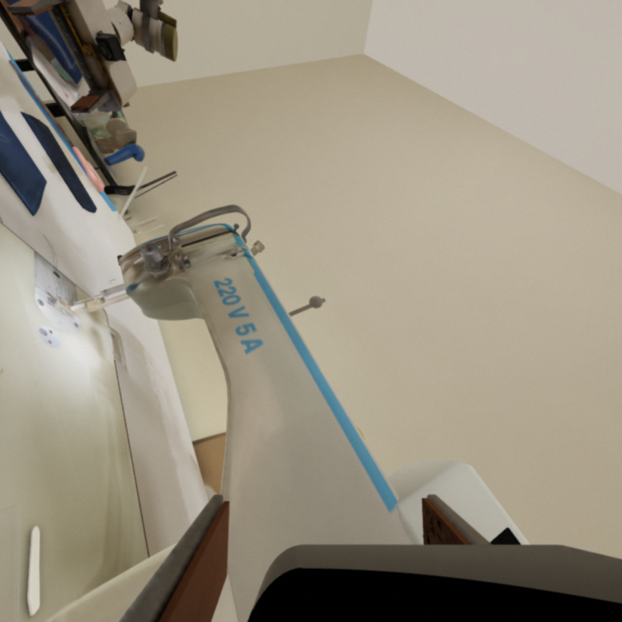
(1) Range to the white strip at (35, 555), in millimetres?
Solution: 130 mm
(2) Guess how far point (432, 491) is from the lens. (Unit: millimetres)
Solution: 156 mm
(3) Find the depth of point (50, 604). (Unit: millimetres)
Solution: 128 mm
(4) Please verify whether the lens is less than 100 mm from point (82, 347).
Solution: no
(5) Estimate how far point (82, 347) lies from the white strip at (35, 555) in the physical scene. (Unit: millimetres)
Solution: 199 mm
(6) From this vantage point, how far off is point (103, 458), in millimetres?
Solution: 222 mm
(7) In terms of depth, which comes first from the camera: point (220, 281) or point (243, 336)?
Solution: point (243, 336)
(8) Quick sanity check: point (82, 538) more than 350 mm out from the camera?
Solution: no
